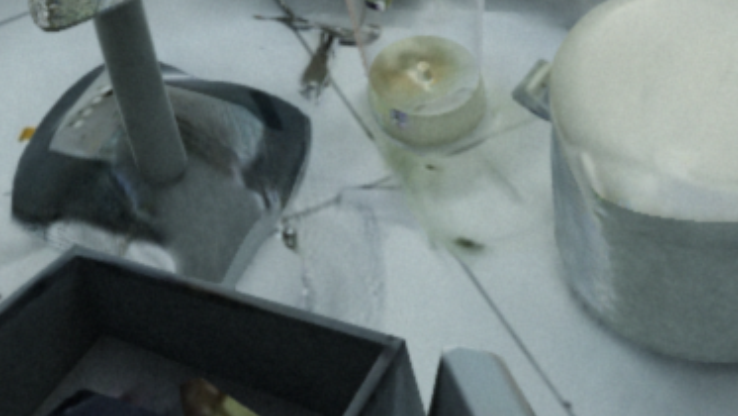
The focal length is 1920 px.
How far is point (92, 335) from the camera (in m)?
1.517
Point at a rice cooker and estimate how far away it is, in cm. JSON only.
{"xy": [733, 78], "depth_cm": 156.5}
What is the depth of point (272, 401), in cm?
144.1
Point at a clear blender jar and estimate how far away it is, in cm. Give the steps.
Position in the image: (400, 16)
Opposite edges: (348, 12), (482, 12)
Apparent size = 482 - 348 = 134 px
Real size: about 12.5 cm
Depth = focal length * real size / apparent size = 1920 * 12.5 / 134 = 179.1 cm
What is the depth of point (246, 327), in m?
1.403
